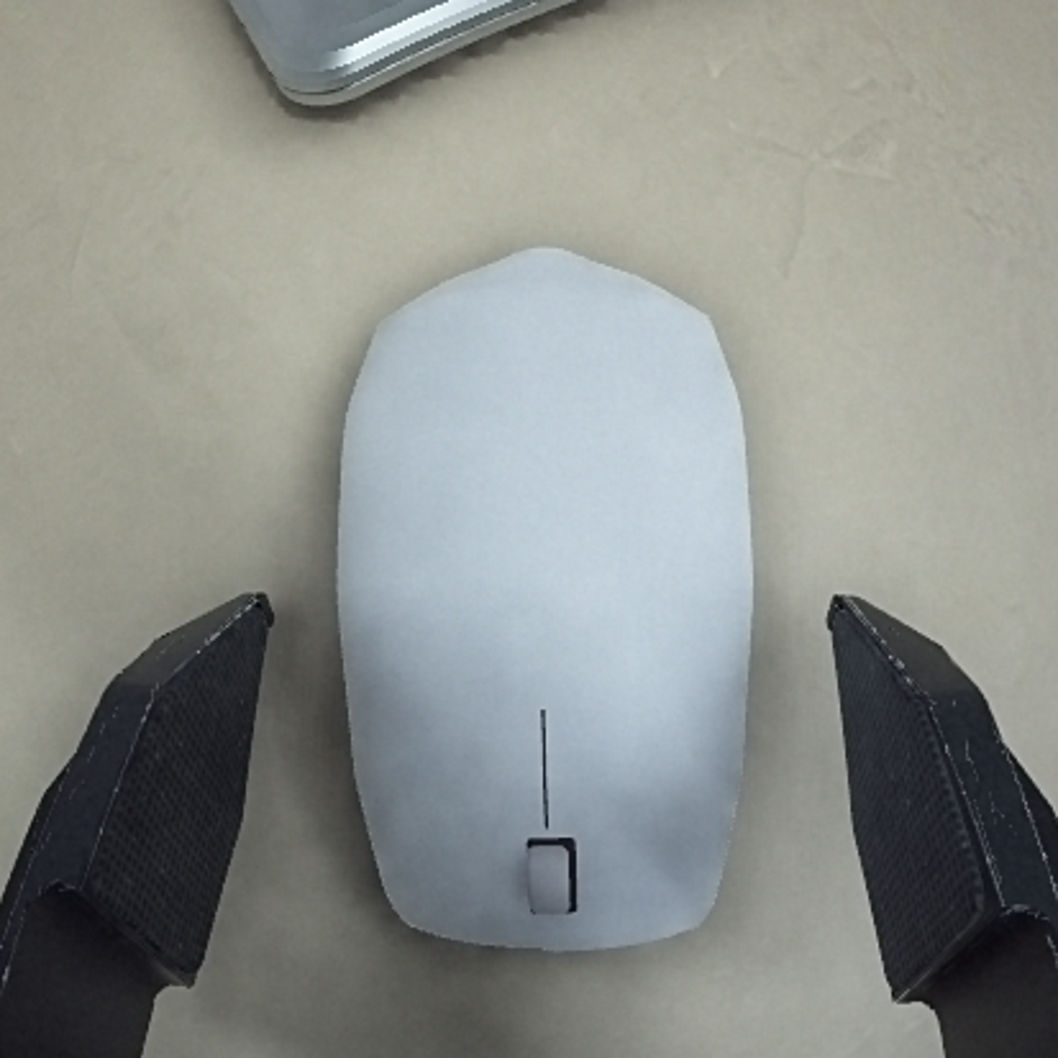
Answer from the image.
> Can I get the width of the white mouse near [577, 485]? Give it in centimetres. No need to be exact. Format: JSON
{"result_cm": 6}
